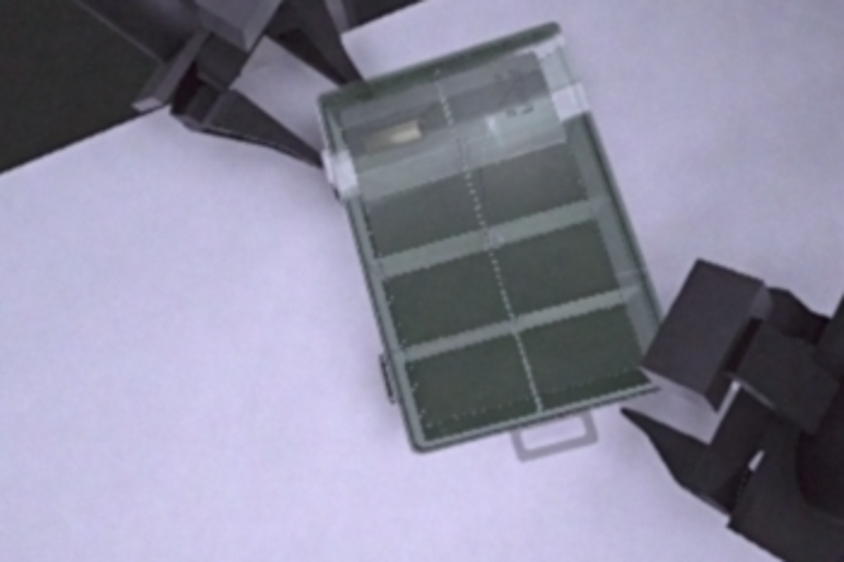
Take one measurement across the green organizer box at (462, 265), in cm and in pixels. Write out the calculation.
Real span ≈ 13.4 cm
Endpoints: (366, 295), (629, 214)
Span in the image = √((629 − 366)² + (295 − 214)²) = 275 px
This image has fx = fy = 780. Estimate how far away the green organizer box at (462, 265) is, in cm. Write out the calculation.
Depth = focal length × real span ÷ span in the image = 780 × 13.4 ÷ 275 = 38.0 cm
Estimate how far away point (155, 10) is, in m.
0.365
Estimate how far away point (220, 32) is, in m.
0.321
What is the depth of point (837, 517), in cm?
27.9
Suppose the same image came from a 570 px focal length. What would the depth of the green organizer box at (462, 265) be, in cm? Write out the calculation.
Depth = focal length × real span ÷ span in the image = 570 × 13.4 ÷ 275 = 27.8 cm
